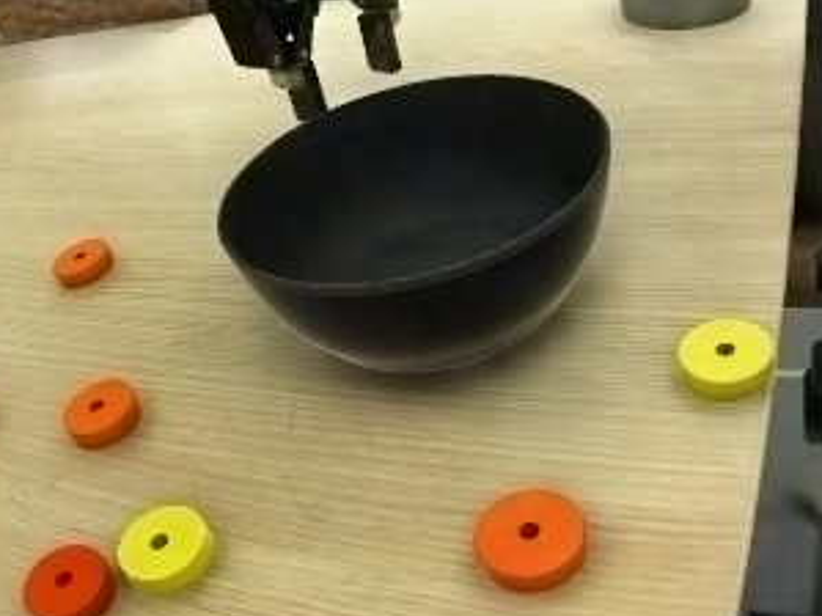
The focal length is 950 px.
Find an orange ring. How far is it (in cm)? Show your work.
Location: (515, 562)
Edges: (472, 541), (587, 541)
Apparent size = 587 - 472 = 115 px
Actual size ~ 3.7 cm
Distance = focal length * actual size / apparent size = 950 * 3.7 / 115 = 30.6 cm
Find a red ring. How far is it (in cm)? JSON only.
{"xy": [61, 573], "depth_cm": 30.8}
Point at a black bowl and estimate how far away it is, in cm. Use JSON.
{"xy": [501, 210], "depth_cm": 46.7}
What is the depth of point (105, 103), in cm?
74.9
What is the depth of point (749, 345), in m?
0.346
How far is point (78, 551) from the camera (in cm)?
31.6
